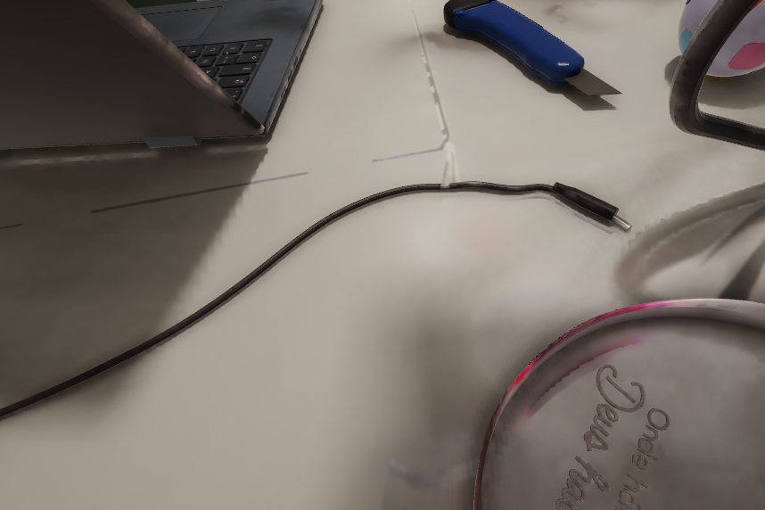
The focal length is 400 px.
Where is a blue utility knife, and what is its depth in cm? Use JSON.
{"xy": [566, 66], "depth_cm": 27.0}
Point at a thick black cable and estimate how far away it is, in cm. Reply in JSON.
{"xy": [680, 95], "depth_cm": 14.4}
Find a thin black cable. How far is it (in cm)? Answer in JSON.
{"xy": [574, 194], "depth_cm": 21.7}
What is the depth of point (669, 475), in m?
0.142
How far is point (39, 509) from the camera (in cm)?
16.8
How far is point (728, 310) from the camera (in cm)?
16.5
